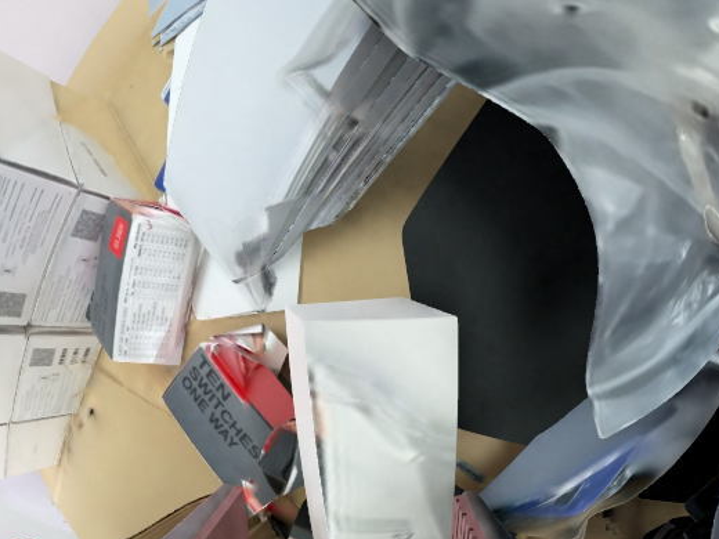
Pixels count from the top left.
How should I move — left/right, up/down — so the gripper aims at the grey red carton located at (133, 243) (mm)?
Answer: left: 136, then up: 101
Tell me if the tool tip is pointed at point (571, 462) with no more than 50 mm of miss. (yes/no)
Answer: no
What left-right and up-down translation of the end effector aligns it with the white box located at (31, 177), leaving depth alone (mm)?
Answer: left: 186, then up: 131
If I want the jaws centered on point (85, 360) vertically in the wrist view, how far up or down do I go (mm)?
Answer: up: 8
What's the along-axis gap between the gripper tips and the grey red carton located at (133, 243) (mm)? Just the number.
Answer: 78
